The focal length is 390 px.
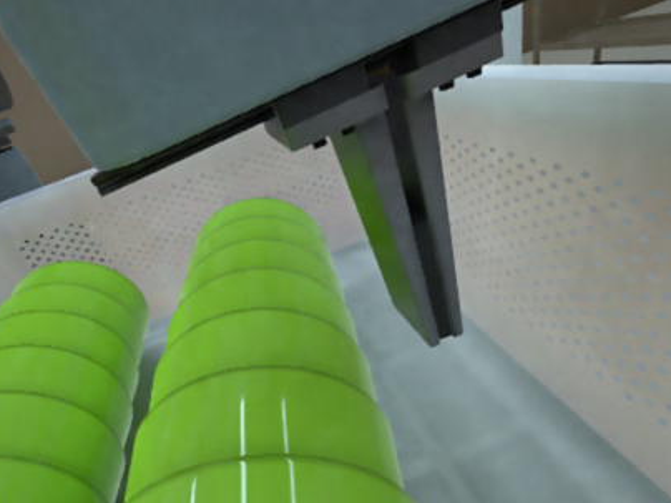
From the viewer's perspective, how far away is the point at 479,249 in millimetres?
258

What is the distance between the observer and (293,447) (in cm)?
11.3

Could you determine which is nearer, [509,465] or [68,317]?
[509,465]

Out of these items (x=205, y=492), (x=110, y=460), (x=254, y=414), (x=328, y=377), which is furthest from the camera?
(x=110, y=460)

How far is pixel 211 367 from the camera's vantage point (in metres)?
0.140

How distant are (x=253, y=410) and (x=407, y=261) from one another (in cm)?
6.9

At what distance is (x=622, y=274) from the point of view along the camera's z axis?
0.574 feet

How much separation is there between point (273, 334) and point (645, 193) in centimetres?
14.6

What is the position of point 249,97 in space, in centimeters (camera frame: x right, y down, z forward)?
(-2.0, -3.4, 8.5)

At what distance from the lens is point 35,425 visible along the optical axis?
15.4 centimetres

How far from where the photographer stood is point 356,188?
13.4 cm

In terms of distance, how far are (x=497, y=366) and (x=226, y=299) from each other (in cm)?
16.9

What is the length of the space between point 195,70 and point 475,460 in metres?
0.212

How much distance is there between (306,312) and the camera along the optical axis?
0.170m

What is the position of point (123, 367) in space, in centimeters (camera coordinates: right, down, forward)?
(-14.0, 7.7, 23.2)

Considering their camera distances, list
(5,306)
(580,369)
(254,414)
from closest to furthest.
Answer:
1. (254,414)
2. (580,369)
3. (5,306)

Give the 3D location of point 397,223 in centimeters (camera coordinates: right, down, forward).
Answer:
(1.7, -0.8, 12.1)

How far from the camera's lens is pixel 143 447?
0.125 m

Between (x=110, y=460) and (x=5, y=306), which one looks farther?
(x=5, y=306)

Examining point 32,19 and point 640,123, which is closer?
point 32,19

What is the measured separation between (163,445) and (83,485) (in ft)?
0.249

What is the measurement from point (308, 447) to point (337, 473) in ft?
0.038

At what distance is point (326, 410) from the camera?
0.129 meters
